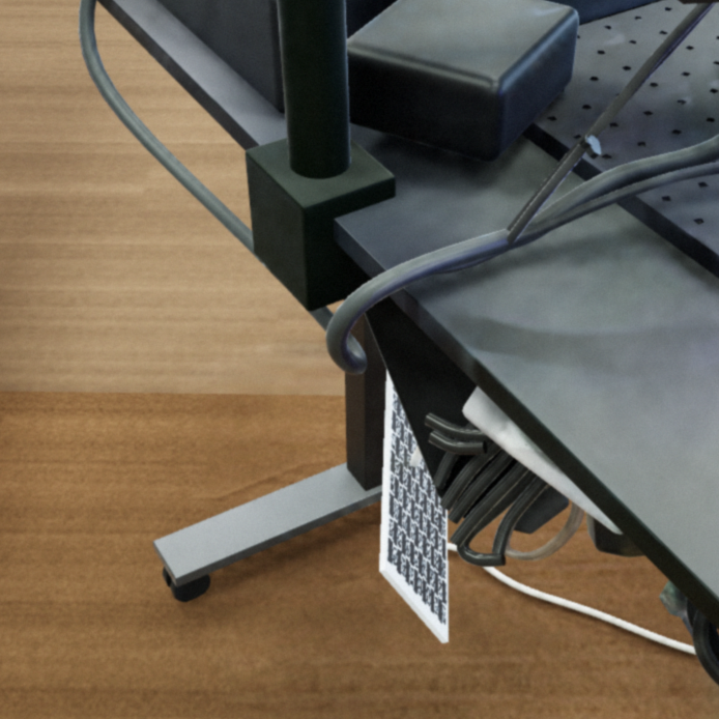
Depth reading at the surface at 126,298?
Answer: Roughly 2.00 m
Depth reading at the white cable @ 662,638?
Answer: Roughly 1.47 m
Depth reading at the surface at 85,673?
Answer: Roughly 1.45 m
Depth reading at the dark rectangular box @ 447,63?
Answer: Roughly 0.68 m
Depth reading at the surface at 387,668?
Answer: Roughly 1.45 m
